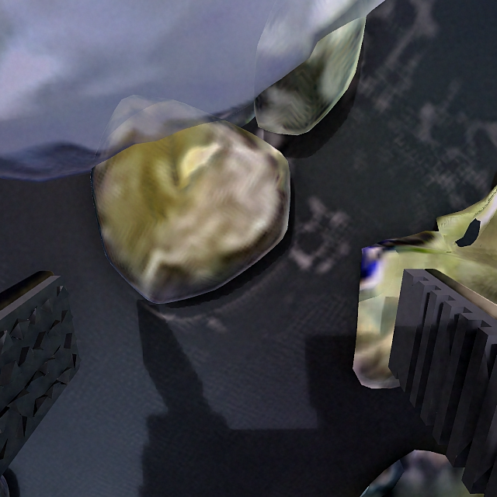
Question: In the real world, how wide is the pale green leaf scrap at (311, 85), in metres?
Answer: 0.012 m

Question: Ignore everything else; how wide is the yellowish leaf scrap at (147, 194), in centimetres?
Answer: 5.1 cm

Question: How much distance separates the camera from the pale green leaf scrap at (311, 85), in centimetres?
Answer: 7.2 cm

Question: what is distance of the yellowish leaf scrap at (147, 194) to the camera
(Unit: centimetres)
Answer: 8.0 cm

